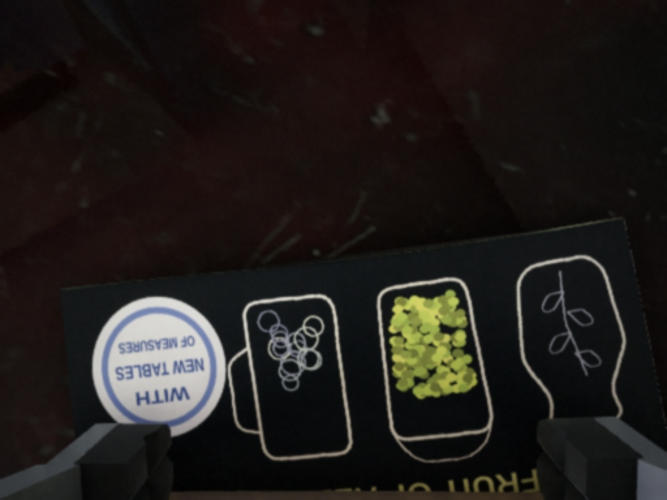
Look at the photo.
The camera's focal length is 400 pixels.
[request] Say the move that gets the fingers lined up with the surface at 457,108. Reply in plain English.
[reply] The lateral and vertical move bringing the gripper in line with the surface at 457,108 is 0.036 metres to the right and 0.087 metres up.
[request] I need to line up with the surface at 491,344. How far sideways? Reply in plain English.
[reply] Measured sideways from the fingers, the position of the surface at 491,344 is 0.035 metres to the right.
[request] Relative to my gripper, is the surface at 16,431 on the left or the right? Reply in plain English.
[reply] To center on the surface at 16,431, the arm must translate left.
